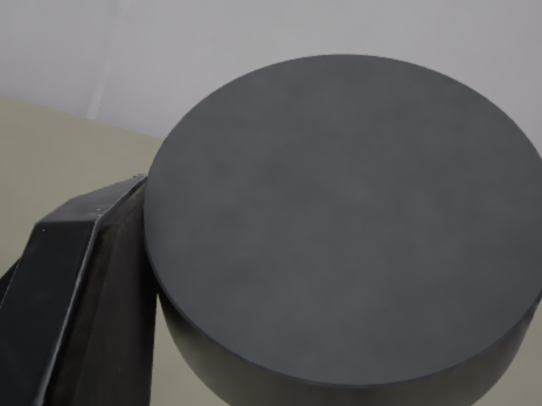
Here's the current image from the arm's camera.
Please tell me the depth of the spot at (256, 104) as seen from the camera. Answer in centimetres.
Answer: 10.5 centimetres
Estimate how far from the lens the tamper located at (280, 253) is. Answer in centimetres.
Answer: 9.1 centimetres
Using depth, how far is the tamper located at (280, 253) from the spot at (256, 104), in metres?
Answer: 0.023 metres
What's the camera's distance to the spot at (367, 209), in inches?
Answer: 3.7 inches
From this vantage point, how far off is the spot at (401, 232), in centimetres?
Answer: 9.2 centimetres
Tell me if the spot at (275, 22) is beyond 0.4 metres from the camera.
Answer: yes
